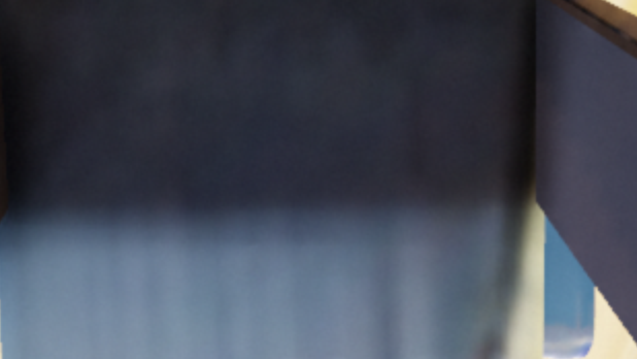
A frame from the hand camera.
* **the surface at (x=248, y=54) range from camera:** 6.6 centimetres
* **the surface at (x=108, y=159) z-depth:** 6.6 centimetres
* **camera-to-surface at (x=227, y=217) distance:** 6.9 centimetres
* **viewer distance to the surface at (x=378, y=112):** 6.9 centimetres
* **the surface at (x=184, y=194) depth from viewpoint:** 6.7 centimetres
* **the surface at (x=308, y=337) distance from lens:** 7.2 centimetres
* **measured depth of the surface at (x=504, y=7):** 6.9 centimetres
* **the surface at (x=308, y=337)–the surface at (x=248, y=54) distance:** 3.8 centimetres
